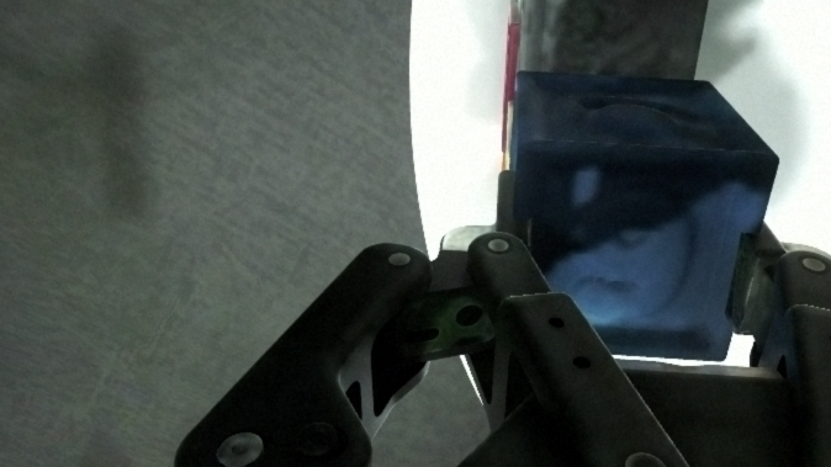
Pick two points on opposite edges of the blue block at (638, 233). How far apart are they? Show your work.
Real span ≈ 7.4 cm
Endpoints: (631, 355), (649, 77)
Span in the image = sqrt((649 - 631)^2 + (355 - 77)^2) = 279 px
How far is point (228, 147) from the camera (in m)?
1.154
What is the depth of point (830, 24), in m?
0.291
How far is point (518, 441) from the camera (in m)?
0.085
